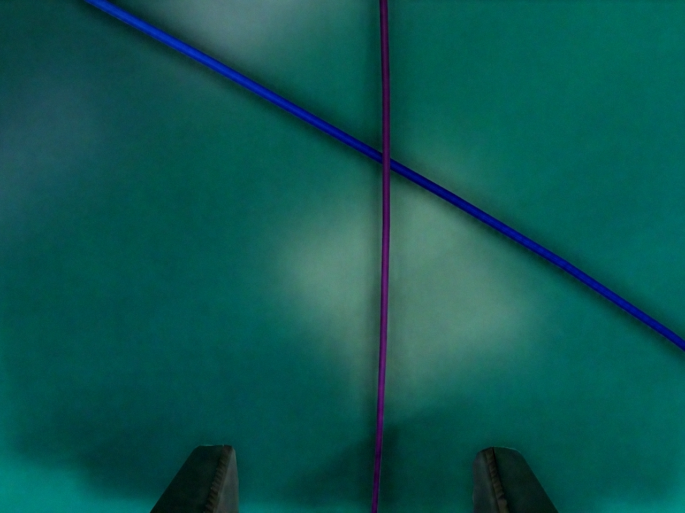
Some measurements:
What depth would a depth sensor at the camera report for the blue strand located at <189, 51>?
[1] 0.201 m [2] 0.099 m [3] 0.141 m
[2]

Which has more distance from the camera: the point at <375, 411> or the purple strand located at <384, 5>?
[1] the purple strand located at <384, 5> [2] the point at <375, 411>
[2]

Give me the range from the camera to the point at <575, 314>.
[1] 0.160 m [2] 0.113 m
[2]

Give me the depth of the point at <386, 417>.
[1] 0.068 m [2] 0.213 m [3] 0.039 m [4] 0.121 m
[4]

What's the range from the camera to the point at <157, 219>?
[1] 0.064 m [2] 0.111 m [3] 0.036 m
[2]

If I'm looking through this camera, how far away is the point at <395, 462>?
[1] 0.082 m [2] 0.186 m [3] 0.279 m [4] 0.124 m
[4]

